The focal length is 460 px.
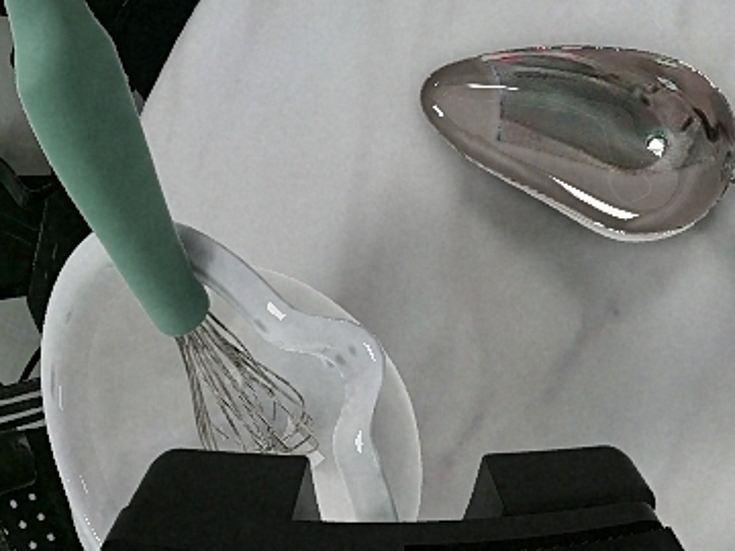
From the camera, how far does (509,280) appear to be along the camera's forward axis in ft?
0.848

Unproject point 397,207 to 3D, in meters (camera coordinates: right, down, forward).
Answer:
(0.019, -0.044, 0.291)

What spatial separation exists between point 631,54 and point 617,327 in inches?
5.88

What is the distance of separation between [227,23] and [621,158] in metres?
0.344

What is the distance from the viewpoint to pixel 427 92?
27.2 centimetres

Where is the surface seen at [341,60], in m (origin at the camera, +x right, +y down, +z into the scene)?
(-0.019, -0.157, 0.308)

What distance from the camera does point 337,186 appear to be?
1.022 ft

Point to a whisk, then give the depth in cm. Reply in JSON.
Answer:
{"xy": [52, 90], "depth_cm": 7.2}

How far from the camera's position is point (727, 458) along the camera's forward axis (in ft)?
0.633

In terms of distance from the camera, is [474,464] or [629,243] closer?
[629,243]

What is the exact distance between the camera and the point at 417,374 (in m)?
0.287

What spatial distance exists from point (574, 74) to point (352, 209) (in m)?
0.167

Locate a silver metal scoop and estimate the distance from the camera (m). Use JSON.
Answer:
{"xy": [584, 133], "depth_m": 0.233}

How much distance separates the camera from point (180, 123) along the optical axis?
0.391m

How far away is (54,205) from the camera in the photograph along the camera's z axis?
1.037m

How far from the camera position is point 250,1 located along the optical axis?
13.81 inches

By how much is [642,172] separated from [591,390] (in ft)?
0.421

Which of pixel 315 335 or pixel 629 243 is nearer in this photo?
pixel 315 335

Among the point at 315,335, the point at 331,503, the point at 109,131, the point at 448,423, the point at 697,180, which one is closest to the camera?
the point at 109,131
